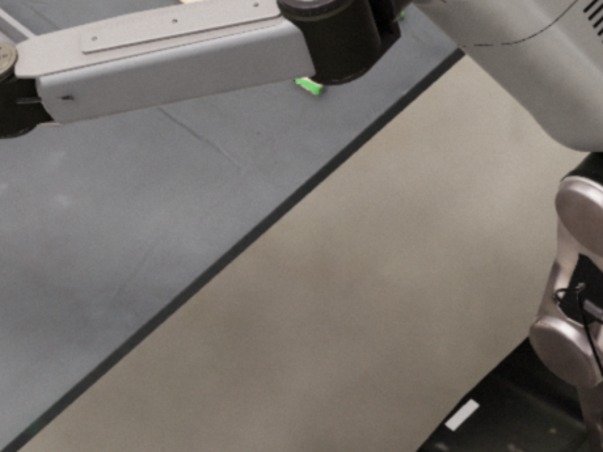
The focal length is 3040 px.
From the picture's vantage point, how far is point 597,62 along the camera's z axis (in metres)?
3.15

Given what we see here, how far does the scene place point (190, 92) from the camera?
309.6 centimetres

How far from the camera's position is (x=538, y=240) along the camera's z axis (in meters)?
4.54

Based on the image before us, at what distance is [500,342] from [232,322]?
39.3 centimetres

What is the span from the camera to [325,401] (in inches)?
173.15

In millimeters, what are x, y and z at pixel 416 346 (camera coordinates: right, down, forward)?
(167, 176, 4446)

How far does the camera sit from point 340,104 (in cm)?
355.6

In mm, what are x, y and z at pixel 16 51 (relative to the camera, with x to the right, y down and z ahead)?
(-292, -179, 3111)

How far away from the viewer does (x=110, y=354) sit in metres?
3.38

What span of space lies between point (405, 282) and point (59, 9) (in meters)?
1.03

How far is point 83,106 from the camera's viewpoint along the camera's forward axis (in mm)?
3107

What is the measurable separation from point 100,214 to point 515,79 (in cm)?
55.0

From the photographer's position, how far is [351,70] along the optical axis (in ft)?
10.09

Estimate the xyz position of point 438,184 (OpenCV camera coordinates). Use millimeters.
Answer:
(207, -63, 4602)

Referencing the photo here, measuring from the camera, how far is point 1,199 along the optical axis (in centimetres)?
349.3

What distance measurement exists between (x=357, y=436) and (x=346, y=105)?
0.92 meters

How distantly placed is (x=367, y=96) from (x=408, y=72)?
0.192ft
